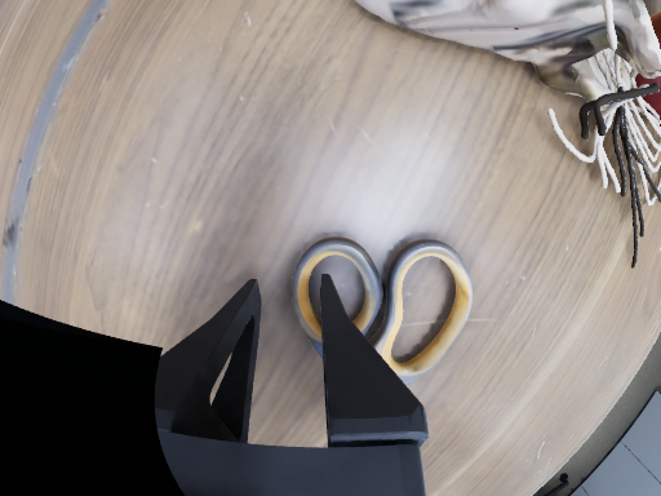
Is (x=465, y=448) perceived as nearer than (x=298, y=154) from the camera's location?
No

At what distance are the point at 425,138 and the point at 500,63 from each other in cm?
6.1

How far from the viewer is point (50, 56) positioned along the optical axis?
125mm

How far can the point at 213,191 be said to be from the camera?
14.4 cm

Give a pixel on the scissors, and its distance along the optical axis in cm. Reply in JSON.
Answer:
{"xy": [394, 308], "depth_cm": 14.1}

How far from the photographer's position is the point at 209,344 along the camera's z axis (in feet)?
0.273

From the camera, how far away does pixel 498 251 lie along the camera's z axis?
14.9 cm

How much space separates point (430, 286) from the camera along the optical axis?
153 millimetres

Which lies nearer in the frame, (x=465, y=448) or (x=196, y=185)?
(x=196, y=185)

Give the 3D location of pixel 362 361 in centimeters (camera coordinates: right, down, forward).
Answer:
(0.7, 2.7, 7.4)

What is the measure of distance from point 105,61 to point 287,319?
0.175 metres

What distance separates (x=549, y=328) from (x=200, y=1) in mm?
264

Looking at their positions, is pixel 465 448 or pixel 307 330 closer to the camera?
pixel 307 330

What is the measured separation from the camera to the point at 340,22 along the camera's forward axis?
128mm

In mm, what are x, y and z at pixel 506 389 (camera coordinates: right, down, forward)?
(108, 86, 166)

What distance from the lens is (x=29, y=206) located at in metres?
0.144

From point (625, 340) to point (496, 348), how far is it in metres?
0.124

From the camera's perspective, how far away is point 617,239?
0.148m
